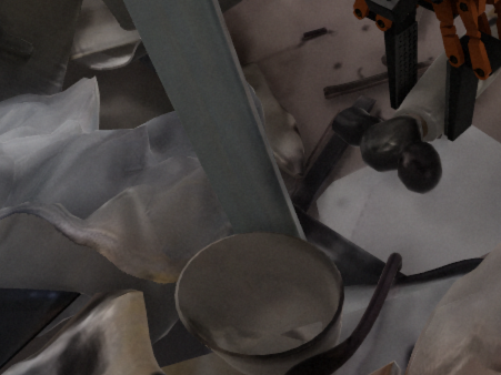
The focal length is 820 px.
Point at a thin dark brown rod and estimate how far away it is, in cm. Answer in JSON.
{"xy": [368, 84], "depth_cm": 63.6}
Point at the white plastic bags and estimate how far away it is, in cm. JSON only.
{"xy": [59, 118], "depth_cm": 61.6}
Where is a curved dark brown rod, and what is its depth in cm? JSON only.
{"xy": [324, 360], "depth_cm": 41.8}
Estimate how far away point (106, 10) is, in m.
0.681
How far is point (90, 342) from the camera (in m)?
0.435
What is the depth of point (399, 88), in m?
0.547
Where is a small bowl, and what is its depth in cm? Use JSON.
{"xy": [259, 292], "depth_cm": 48.6}
